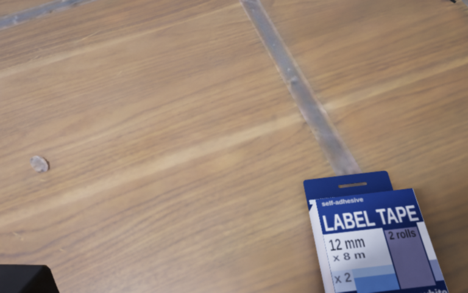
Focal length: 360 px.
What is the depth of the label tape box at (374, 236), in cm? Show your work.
Physical size ≈ 8.3 cm
Opposite edges: (316, 248), (425, 226)
Size in pixels = √((425 − 316)² + (248 − 226)²) = 111 px
Depth = focal length × physical size / size in pixels = 360 × 8.3 / 111 = 26.9 cm
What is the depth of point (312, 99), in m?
0.37
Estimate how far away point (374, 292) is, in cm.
25.0
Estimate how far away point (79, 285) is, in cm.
29.7
